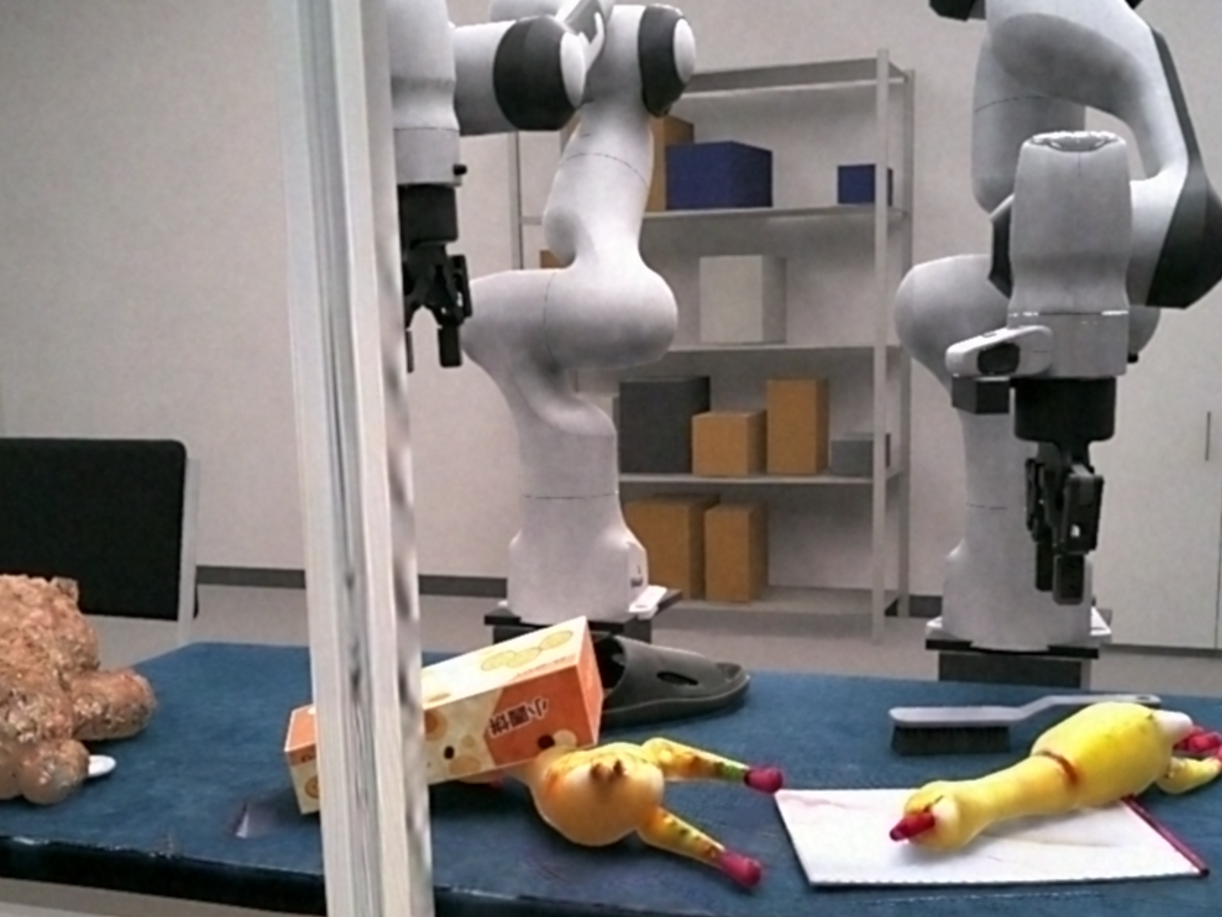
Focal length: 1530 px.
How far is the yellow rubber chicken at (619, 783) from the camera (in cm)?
102.0
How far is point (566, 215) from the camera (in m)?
1.71
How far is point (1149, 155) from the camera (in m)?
1.24
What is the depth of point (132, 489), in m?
2.33
